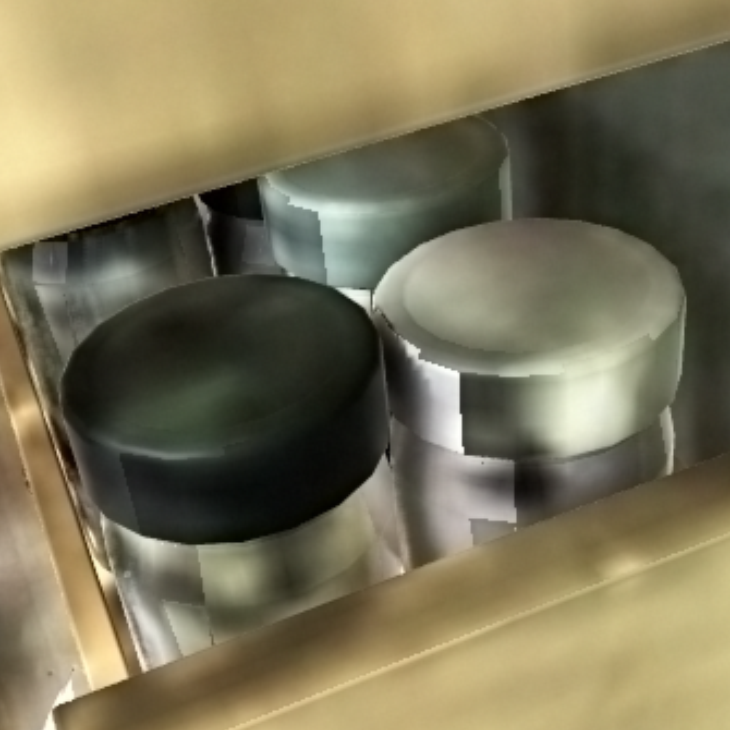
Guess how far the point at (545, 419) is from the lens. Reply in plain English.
The range from the camera to the point at (545, 419) is 150 mm.
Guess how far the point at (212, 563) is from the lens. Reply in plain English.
The range from the camera to the point at (212, 563) is 145 mm.
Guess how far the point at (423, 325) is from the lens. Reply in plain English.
The range from the camera to the point at (423, 325) is 158 mm.
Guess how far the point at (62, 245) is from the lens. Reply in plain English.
The range from the camera to the point at (62, 245) is 218 mm.
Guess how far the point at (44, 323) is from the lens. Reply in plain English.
The range from the camera to the point at (44, 323) is 228 mm.
